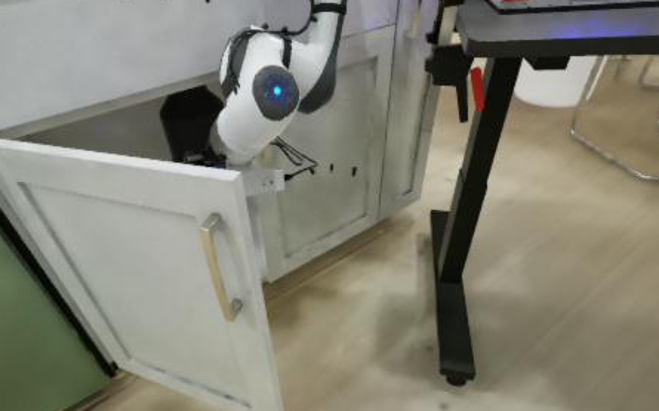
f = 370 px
The camera sees the cabinet door at pixel (190, 334) at a depth of 59.3 centimetres.
The extra depth of the spot at (599, 243) over the spot at (440, 73) is 63.2 centimetres.
Along the optical axis, the spot at (397, 179) is offset behind the spot at (351, 132) by 24.1 centimetres.
